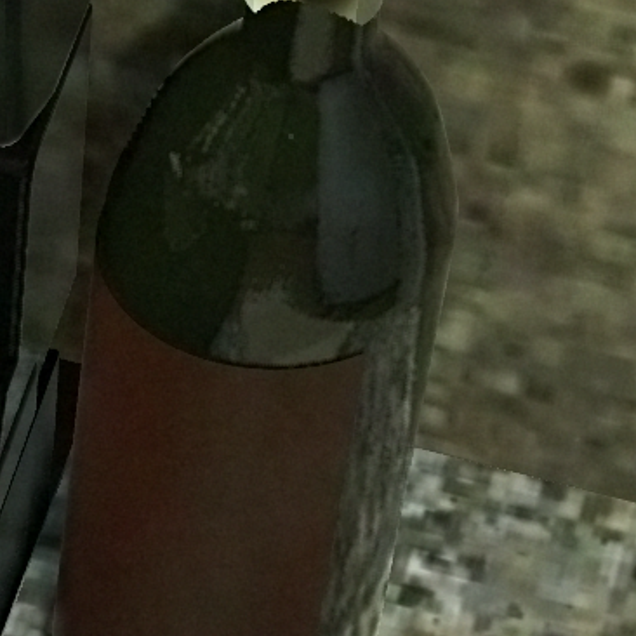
From the viewpoint of this photo, the surface at 70,621 is 111 centimetres away.
Judging by eye, the dark bottle at 285,536 is 106 centimetres from the camera.
The range from the camera to the surface at 501,371 is 117 centimetres.
